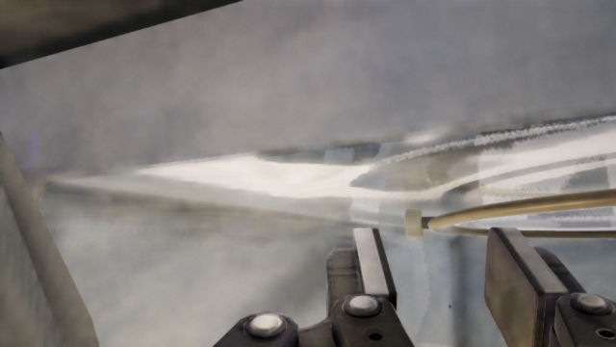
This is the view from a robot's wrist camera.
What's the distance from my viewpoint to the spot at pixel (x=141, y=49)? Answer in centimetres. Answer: Somewhere near 11.9 centimetres.
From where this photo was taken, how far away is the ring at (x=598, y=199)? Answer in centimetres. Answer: Its depth is about 11.4 centimetres.
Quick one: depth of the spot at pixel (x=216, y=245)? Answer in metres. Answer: Looks like 0.181 metres.
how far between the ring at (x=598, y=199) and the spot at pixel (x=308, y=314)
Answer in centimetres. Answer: That's roughly 12.7 centimetres.
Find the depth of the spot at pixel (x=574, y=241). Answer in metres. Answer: 0.333 metres.
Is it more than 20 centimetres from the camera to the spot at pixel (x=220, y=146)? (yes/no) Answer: no
